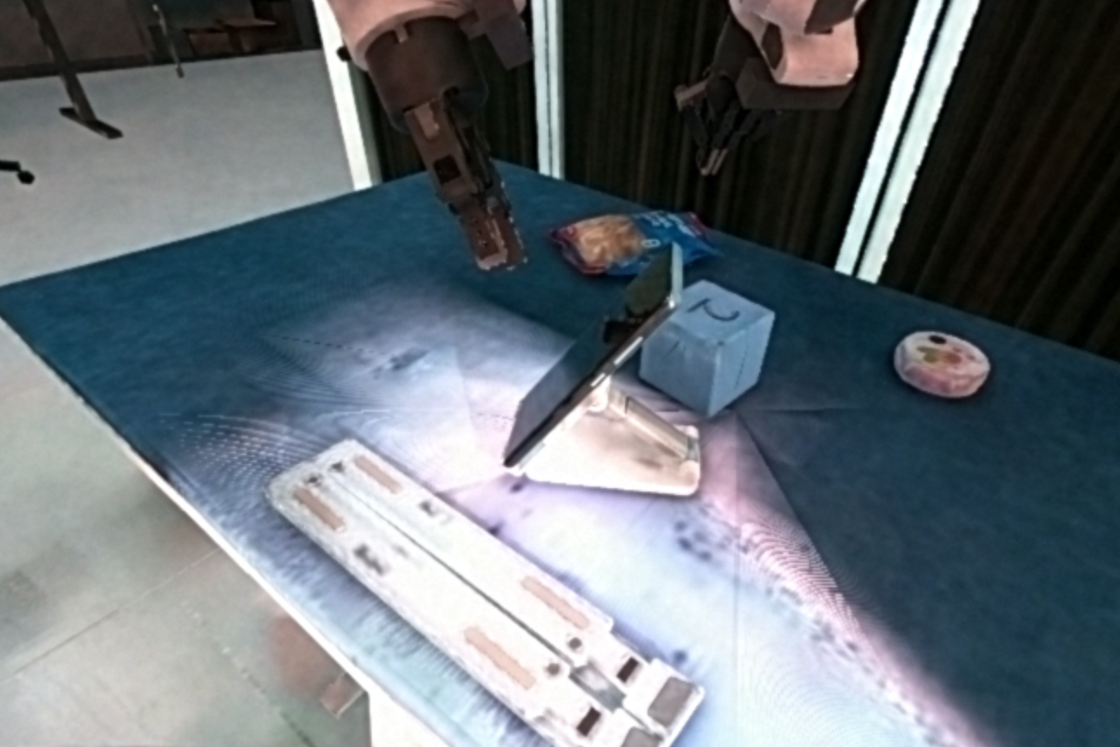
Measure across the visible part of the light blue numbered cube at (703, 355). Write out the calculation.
Physical span: about 9.3 cm
Edges: (677, 399), (739, 296)
Span in the image = sqrt((739 - 677)^2 + (399 - 296)^2) = 120 px
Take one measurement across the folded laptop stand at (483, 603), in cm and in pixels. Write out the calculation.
Physical span: about 6.2 cm
Edges: (444, 651), (522, 557)
Span in the image = sqrt((522 - 444)^2 + (651 - 557)^2) = 122 px
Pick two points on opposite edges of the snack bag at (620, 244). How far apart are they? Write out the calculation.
Physical span: about 16.4 cm
Edges: (562, 251), (706, 235)
Span in the image = sqrt((706 - 562)^2 + (251 - 235)^2) = 145 px
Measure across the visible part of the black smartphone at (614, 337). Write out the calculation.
Physical span: about 16.2 cm
Edges: (503, 456), (682, 265)
Span in the image = sqrt((682 - 503)^2 + (456 - 265)^2) = 262 px
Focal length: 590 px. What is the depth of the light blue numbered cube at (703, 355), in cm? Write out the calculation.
Depth = focal length * physical span / span in the image = 590 * 9.3 / 120 = 45.7 cm
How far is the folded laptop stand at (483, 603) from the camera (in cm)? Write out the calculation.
Depth = focal length * physical span / span in the image = 590 * 6.2 / 122 = 30.0 cm
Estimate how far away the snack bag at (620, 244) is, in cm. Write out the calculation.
Depth = focal length * physical span / span in the image = 590 * 16.4 / 145 = 66.7 cm
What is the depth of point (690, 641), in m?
0.31
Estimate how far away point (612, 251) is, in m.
0.61
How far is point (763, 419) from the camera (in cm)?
45.5
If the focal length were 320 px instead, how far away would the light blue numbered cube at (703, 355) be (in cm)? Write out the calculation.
Depth = focal length * physical span / span in the image = 320 * 9.3 / 120 = 24.8 cm
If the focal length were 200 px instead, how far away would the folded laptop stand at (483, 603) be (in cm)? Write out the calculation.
Depth = focal length * physical span / span in the image = 200 * 6.2 / 122 = 10.2 cm
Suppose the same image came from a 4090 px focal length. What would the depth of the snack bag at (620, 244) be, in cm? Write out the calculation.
Depth = focal length * physical span / span in the image = 4090 * 16.4 / 145 = 462.6 cm
